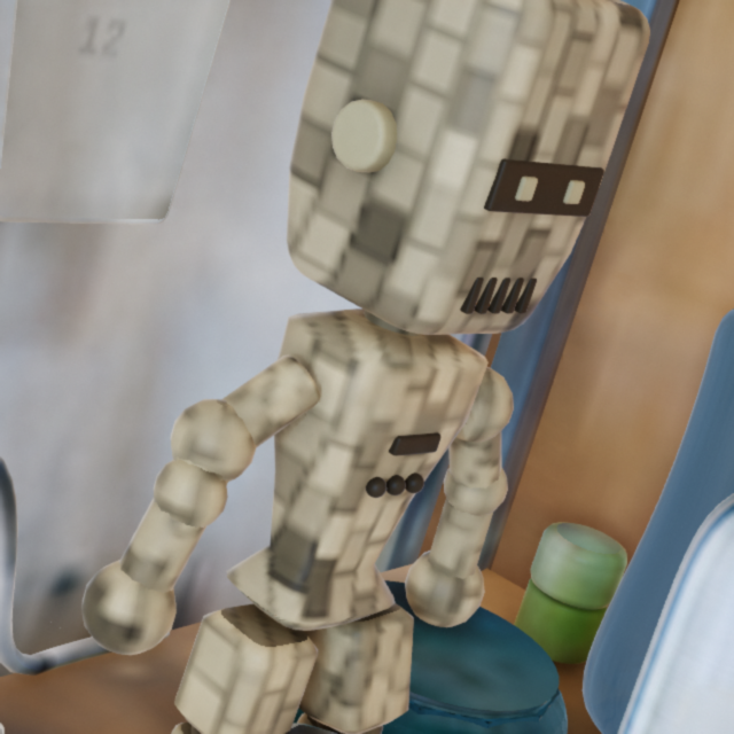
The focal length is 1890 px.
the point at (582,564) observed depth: 66 cm
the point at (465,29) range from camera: 40 cm
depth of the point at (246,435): 43 cm
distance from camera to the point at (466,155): 41 cm
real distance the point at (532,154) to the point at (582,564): 28 cm
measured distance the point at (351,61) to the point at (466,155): 4 cm
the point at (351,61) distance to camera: 43 cm
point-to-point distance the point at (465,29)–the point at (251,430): 10 cm
